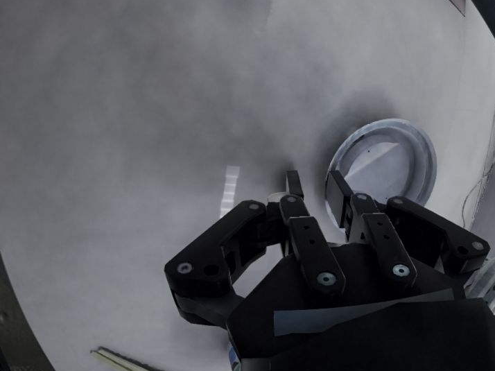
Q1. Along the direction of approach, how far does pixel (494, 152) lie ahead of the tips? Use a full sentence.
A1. The axial distance from the jaws to pixel (494, 152) is 0.128 m.

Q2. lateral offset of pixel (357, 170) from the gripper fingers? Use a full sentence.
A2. To line the gripper up with pixel (357, 170), it needs to move 0.034 m to the right.

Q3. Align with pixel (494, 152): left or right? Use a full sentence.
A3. Relative to my fingers, pixel (494, 152) is on my right.

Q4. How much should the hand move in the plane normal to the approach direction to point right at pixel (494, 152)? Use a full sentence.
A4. The sideways and vertical offset from the gripper's axis to pixel (494, 152) is 0.327 m to the right and 0.012 m down.

